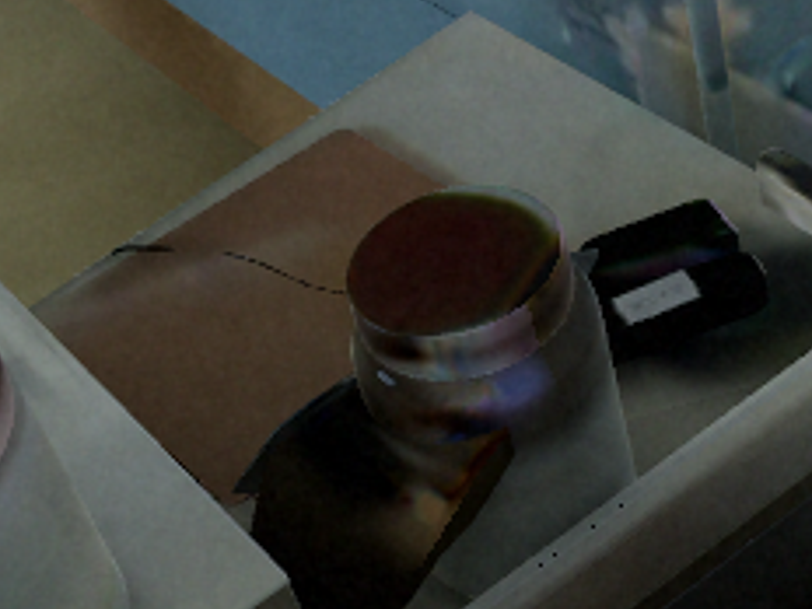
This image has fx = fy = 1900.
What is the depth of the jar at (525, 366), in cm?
76.0
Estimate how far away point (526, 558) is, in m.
0.813
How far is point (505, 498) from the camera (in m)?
0.785
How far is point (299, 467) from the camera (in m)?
0.817
